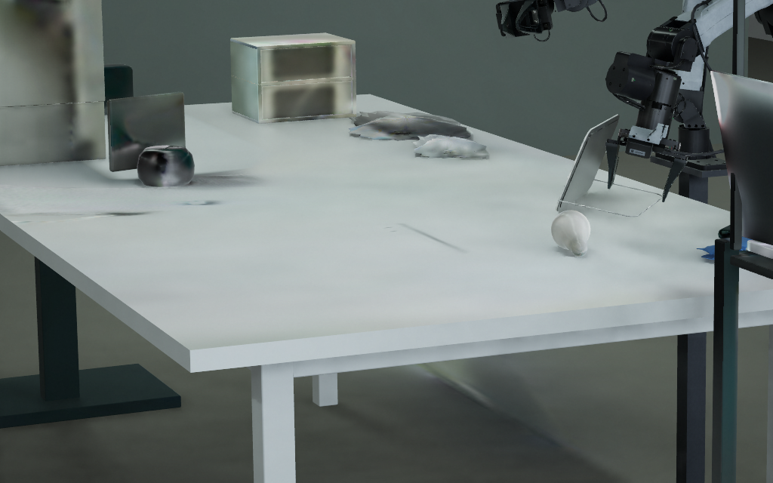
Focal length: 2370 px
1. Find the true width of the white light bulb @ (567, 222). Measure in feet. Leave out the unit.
0.2
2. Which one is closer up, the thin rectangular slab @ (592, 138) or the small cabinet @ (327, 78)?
thin rectangular slab
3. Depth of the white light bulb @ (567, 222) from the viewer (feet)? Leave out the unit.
12.8
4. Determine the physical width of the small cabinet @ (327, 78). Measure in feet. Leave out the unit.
1.0
